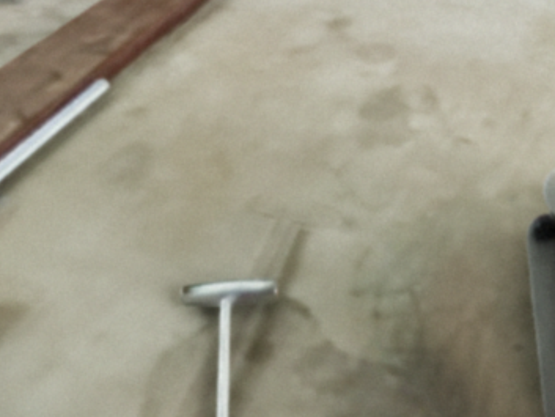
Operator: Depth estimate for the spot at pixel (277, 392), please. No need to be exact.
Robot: 8 in
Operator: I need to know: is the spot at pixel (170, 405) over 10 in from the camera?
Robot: No
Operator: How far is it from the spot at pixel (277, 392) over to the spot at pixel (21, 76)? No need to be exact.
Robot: 10 in
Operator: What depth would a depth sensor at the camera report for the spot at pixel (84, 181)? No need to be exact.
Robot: 13 in
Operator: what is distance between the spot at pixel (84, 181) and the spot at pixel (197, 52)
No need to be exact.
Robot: 5 in
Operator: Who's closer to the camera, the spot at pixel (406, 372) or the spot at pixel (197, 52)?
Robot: The spot at pixel (406, 372)
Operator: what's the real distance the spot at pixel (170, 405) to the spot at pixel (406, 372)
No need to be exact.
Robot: 3 in
